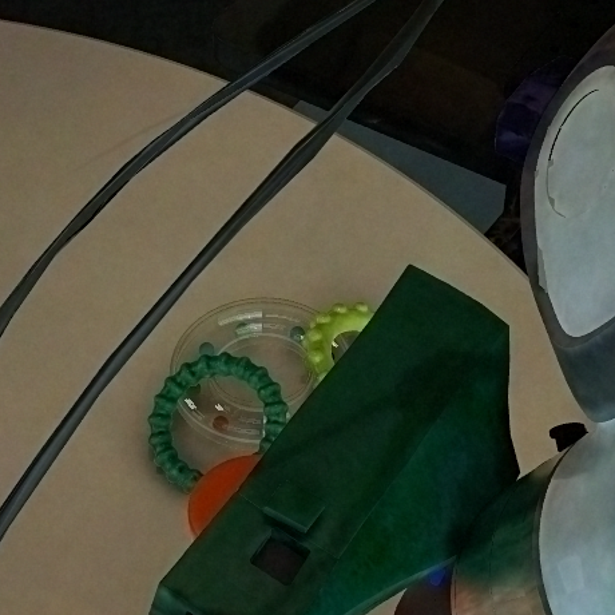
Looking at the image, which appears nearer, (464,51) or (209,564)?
(209,564)

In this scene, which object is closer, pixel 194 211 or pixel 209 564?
pixel 209 564

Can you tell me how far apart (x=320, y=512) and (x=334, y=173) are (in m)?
0.484

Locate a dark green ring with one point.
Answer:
(182, 377)

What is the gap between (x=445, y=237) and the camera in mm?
960

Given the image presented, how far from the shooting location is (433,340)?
1.860ft

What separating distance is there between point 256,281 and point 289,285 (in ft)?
0.053

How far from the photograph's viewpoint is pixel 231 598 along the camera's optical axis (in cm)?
50.8

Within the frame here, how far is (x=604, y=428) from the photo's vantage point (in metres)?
0.487

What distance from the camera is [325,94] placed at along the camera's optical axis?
1.120 m

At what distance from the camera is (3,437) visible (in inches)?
34.55

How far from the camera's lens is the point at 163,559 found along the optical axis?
2.727 ft

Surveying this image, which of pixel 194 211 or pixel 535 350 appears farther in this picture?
pixel 194 211

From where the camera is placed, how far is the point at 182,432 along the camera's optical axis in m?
0.878

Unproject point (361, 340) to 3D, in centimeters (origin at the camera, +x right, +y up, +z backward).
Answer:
(1.5, -0.9, -56.4)

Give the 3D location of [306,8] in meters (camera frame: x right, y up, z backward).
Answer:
(0.000, 0.175, -1.159)

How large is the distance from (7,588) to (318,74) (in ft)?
1.340

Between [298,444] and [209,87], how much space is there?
52.6 centimetres
